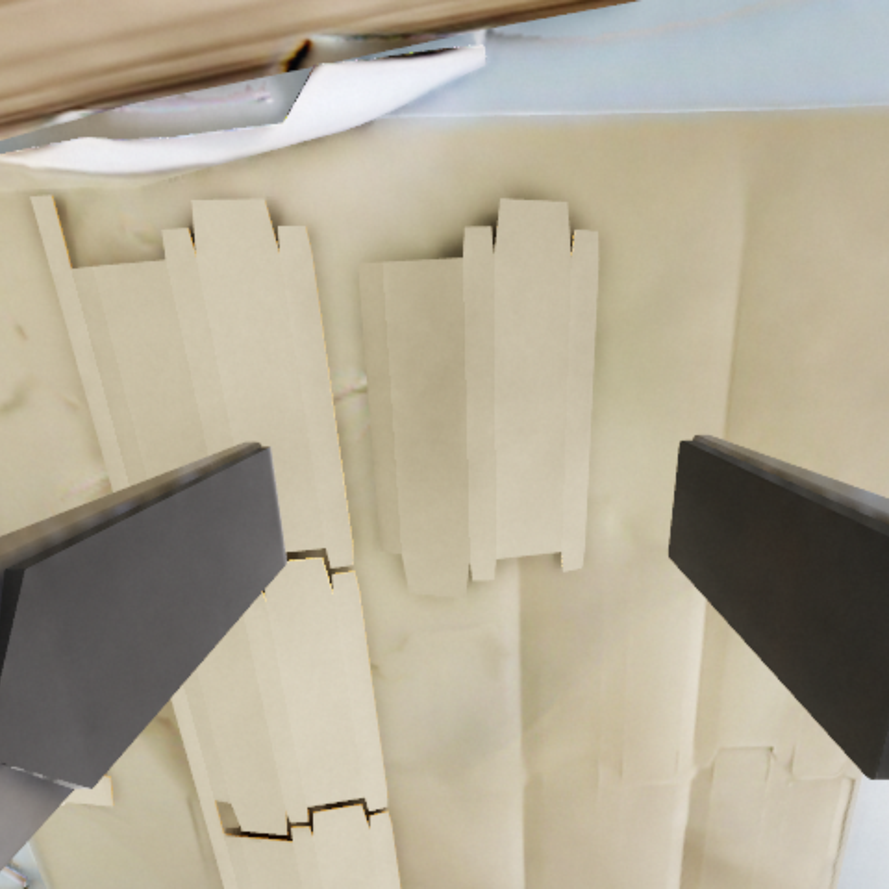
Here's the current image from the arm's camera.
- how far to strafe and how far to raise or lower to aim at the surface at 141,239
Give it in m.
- left: 0.114 metres, then up: 0.069 metres
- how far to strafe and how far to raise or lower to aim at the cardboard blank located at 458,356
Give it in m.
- left: 0.007 metres, then up: 0.031 metres
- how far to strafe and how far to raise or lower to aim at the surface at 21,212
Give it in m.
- left: 0.153 metres, then up: 0.078 metres
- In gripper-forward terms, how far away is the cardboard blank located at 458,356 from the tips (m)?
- about 0.056 metres
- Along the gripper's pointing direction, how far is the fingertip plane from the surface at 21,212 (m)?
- about 0.067 metres
